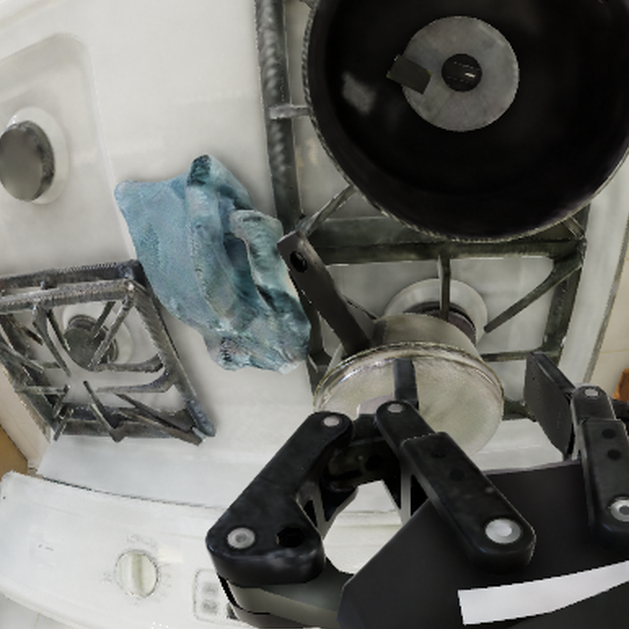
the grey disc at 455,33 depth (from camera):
21.3 centimeters
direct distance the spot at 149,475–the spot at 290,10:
54.4 centimeters
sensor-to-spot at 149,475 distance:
51.1 centimeters
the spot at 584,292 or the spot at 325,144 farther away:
the spot at 584,292
